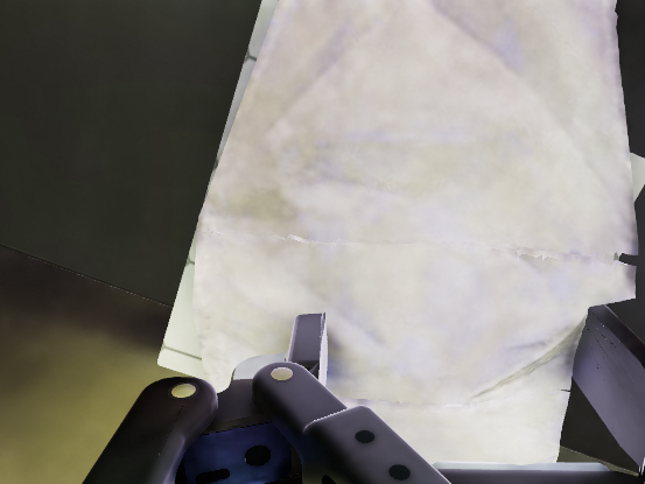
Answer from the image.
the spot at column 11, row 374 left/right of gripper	left
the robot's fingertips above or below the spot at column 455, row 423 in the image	above
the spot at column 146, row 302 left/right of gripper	left
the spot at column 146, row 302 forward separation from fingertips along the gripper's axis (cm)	34.1
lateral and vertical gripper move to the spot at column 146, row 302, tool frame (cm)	left by 20.9 / down by 14.8
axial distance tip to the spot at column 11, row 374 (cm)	18.7
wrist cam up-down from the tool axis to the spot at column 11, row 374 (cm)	down by 13.0
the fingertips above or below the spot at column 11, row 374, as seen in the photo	above
